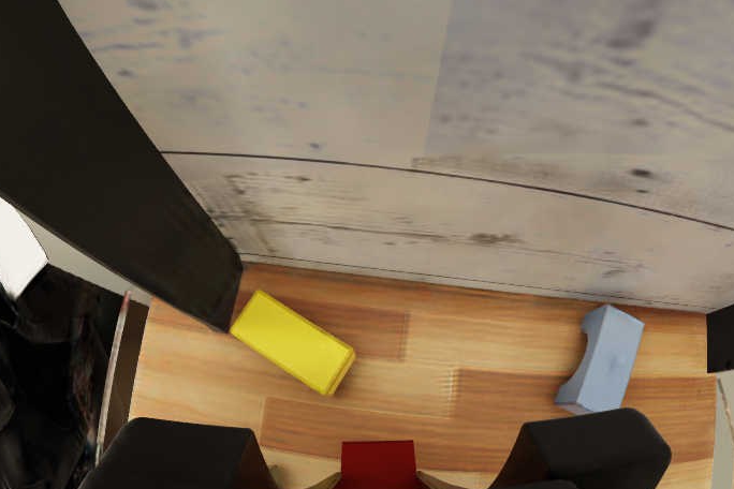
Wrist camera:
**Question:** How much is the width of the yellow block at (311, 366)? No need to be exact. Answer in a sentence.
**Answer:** Side to side, the width of the yellow block at (311, 366) is about 3 cm.

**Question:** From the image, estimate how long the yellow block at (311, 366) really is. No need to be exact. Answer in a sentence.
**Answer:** The longest side of the yellow block at (311, 366) is approximately 6 cm.

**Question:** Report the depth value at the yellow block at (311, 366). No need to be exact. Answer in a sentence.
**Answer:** The yellow block at (311, 366) lies at roughly 20 cm from the camera.

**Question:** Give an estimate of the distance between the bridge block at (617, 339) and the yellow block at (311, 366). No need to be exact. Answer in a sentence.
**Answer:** The distance separating the bridge block at (617, 339) and the yellow block at (311, 366) is roughly 17 cm.

